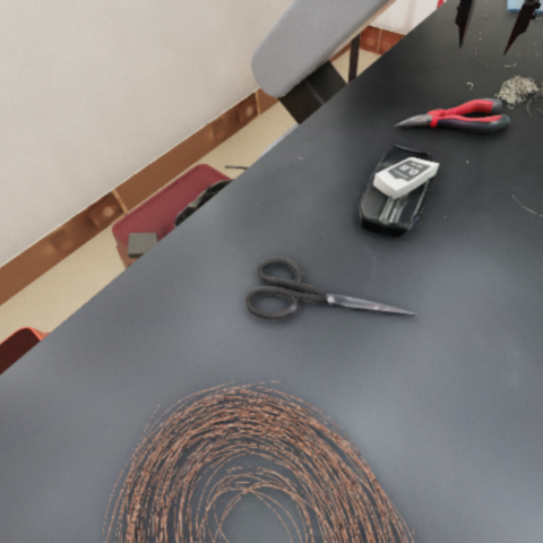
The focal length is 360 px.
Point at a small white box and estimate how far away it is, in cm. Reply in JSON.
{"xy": [395, 175], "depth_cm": 35.3}
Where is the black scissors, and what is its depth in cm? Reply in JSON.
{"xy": [316, 294], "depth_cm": 32.2}
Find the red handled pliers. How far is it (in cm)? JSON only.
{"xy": [451, 121], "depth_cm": 43.1}
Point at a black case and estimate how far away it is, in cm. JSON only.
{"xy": [404, 215], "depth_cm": 34.4}
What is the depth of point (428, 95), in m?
0.482
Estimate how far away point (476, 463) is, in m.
0.245
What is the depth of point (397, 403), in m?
0.270
